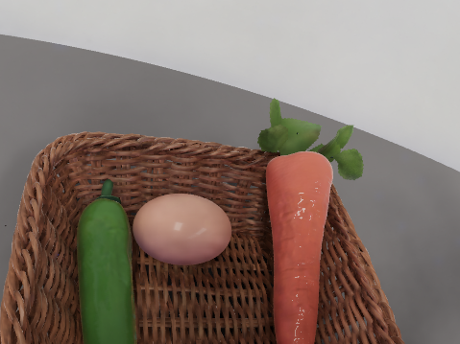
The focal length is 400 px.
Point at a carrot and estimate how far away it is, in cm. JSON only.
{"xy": [310, 182], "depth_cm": 22.7}
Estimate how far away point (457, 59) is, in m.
0.388
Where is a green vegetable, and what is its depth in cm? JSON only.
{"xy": [99, 309], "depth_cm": 18.3}
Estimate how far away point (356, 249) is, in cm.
22.9
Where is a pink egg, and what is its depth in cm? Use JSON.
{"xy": [177, 217], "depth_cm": 21.8}
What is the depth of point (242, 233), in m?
0.282
